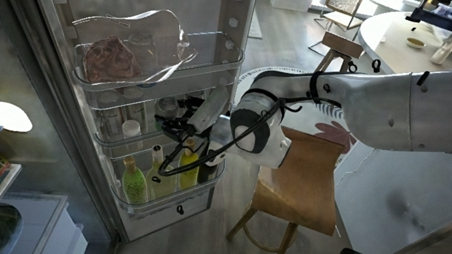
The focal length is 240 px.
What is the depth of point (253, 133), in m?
0.459
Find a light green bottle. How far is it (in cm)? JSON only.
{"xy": [131, 174], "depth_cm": 68.7}
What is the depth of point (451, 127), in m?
0.275
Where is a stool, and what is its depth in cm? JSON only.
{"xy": [347, 46], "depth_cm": 203.7}
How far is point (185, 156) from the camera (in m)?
0.770
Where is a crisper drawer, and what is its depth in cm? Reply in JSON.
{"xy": [75, 246], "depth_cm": 99.2}
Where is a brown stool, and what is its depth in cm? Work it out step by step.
Location: (311, 181)
Opposite edges: (256, 182), (334, 207)
Apparent span = √((334 - 256)² + (207 - 182)²) = 82 px
Actual span ≈ 34.1 cm
Distance from the camera = focal length × actual span / apparent span = 240 × 34.1 / 82 = 99.8 cm
